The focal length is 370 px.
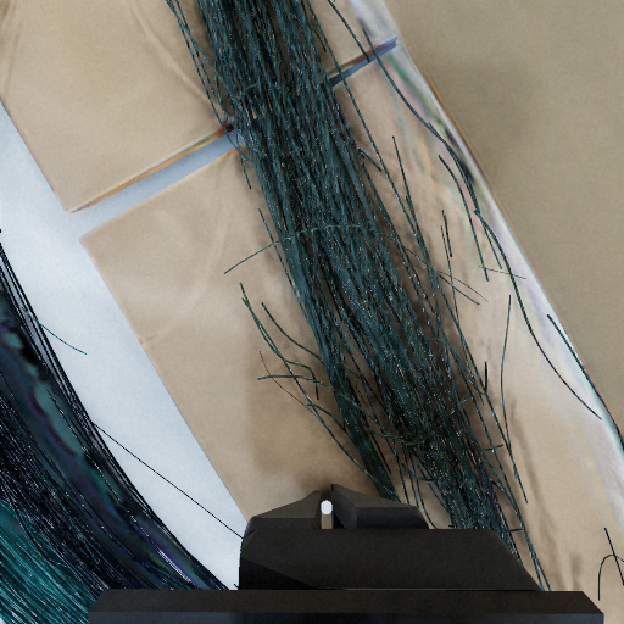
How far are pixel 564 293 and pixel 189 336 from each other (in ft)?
0.546

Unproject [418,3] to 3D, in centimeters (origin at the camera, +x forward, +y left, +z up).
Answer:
(14.3, -4.1, 12.0)

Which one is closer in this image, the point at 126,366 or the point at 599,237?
the point at 599,237

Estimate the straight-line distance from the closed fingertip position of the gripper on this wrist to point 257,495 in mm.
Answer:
33

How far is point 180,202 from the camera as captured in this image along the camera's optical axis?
16.8 centimetres

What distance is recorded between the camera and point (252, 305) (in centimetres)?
17.0

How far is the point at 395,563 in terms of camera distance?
0.299 ft

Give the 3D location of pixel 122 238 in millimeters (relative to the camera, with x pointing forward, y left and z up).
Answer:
(169, 87, 34)

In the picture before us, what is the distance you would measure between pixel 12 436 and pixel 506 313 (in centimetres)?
23.5

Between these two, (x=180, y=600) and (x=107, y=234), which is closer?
(x=180, y=600)

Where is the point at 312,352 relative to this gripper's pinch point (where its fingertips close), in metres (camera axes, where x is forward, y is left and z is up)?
(-0.007, 0.006, 0.071)

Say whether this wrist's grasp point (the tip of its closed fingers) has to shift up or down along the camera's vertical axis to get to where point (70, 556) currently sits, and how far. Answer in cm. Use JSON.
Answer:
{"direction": "down", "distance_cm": 2.3}

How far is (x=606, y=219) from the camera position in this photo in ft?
0.392

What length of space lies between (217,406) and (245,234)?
8.1 centimetres

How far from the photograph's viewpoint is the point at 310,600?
76 mm

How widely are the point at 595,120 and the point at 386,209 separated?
3.09 inches

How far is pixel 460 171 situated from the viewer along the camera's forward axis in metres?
0.166

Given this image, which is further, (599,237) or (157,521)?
(157,521)

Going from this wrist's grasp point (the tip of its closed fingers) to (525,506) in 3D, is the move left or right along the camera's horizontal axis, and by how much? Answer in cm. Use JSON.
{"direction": "right", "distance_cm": 9.5}

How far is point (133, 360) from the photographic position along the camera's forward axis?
0.178 m

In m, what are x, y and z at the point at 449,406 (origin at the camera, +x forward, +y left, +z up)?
(0.173, -0.064, -0.044)

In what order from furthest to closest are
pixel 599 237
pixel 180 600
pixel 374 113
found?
pixel 374 113 → pixel 599 237 → pixel 180 600

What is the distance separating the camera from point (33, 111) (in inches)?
6.53

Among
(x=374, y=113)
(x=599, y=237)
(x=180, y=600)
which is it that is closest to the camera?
(x=180, y=600)

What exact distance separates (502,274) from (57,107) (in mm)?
215

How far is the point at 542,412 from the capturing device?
174 millimetres

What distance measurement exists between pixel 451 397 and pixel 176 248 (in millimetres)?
140
